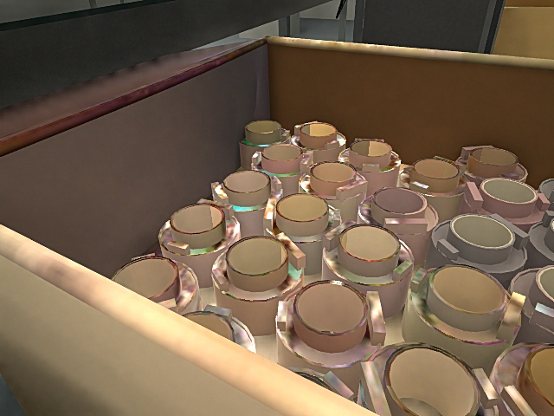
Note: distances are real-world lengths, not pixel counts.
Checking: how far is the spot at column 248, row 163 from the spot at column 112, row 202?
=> about 168 millimetres
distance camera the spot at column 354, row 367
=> about 182 millimetres
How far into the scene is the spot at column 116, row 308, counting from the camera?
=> about 98 millimetres
